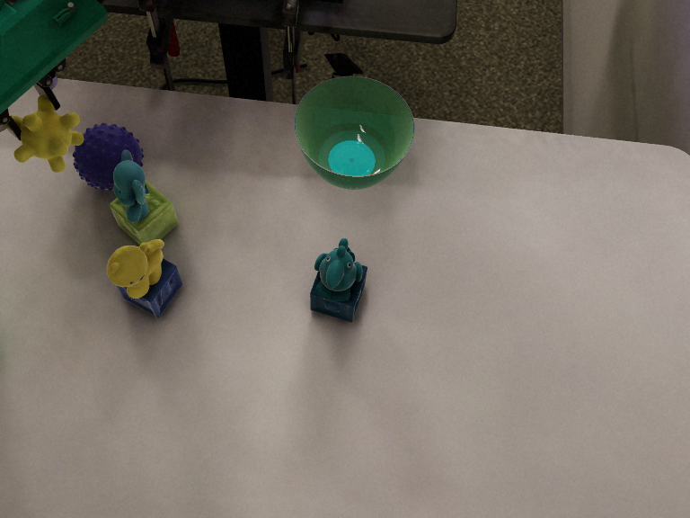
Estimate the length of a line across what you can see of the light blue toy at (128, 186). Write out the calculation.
Real size ≈ 4.0 cm
Edge pixels: (115, 193), (145, 178)
Apparent size = √((145 − 115)² + (193 − 178)²) = 34 px
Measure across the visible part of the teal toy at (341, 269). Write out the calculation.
Real size ≈ 5.4 cm
Edge pixels: (315, 269), (362, 269)
Apparent size = 362 − 315 = 47 px
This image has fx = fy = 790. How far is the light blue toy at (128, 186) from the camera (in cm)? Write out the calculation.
Depth = focal length × real size / apparent size = 790 × 4.0 / 34 = 92.9 cm
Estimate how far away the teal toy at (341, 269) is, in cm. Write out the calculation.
Depth = focal length × real size / apparent size = 790 × 5.4 / 47 = 90.8 cm
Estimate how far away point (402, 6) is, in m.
1.047
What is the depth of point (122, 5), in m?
1.029
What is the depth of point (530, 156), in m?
1.076
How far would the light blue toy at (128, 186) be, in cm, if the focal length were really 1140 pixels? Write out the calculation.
Depth = focal length × real size / apparent size = 1140 × 4.0 / 34 = 134.1 cm
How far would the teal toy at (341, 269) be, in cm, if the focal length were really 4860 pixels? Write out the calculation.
Depth = focal length × real size / apparent size = 4860 × 5.4 / 47 = 558.4 cm
